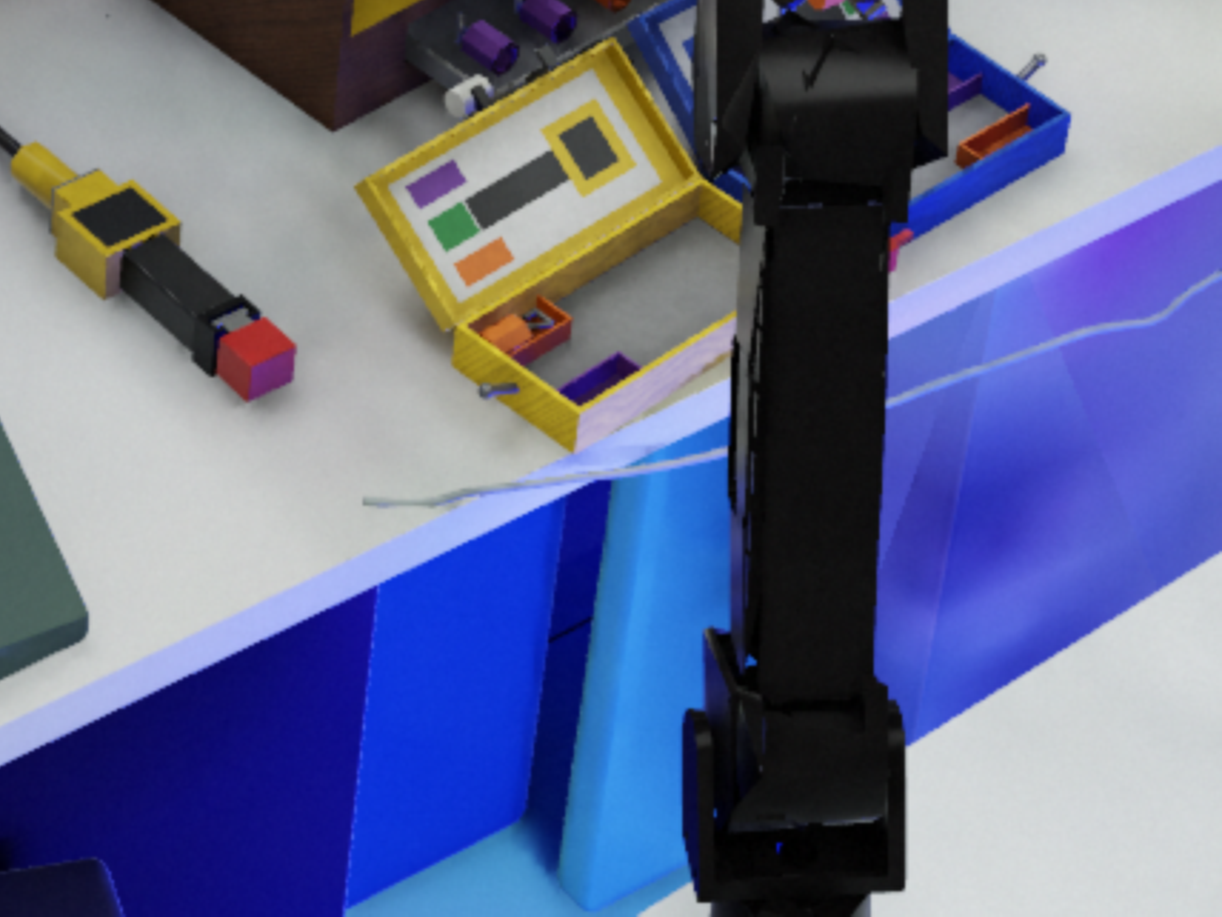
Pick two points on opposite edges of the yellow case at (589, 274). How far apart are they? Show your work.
True span ≈ 17.1 cm
Opposite edges: (467, 80), (667, 396)
Apparent span = √((667 - 467)² + (396 - 80)²) = 374 px
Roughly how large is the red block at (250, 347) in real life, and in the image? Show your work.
True span ≈ 3.9 cm
Opposite edges: (232, 311), (272, 391)
Apparent span = √((272 - 232)² + (391 - 311)²) = 89 px
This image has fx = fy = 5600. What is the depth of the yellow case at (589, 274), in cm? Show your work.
Distance from the camera = focal length · true span / apparent span = 5600 · 17.1 / 374 = 256.0 cm
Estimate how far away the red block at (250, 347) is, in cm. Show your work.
Distance from the camera = focal length · true span / apparent span = 5600 · 3.9 / 89 = 245.4 cm
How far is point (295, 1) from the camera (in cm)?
254.3
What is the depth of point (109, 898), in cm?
255.9
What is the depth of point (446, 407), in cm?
242.6
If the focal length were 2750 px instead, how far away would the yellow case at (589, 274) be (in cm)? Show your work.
Distance from the camera = focal length · true span / apparent span = 2750 · 17.1 / 374 = 125.7 cm
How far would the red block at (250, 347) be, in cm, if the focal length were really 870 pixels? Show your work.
Distance from the camera = focal length · true span / apparent span = 870 · 3.9 / 89 = 38.1 cm
